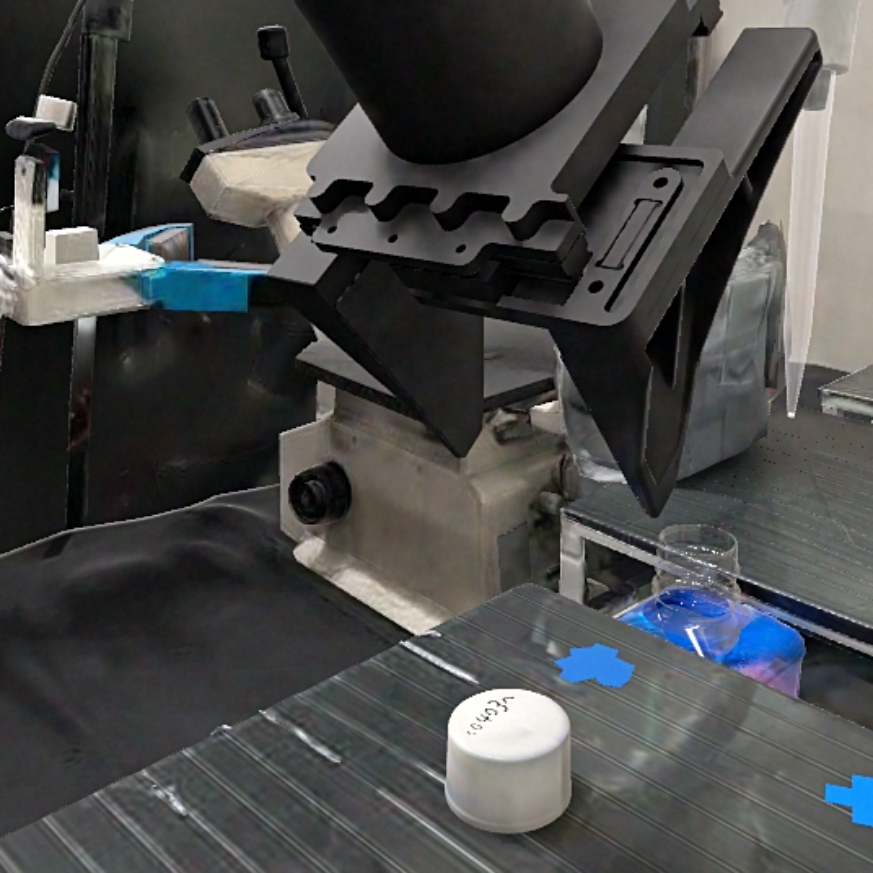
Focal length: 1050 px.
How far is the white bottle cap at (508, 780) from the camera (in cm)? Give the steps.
Physical size: about 4.5 cm
Opposite edges: (508, 689), (508, 833)
Apparent size = 833 - 689 = 144 px
Depth = focal length * physical size / apparent size = 1050 * 4.5 / 144 = 32.8 cm
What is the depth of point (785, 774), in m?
0.349
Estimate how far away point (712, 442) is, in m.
0.613
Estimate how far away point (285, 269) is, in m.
0.273
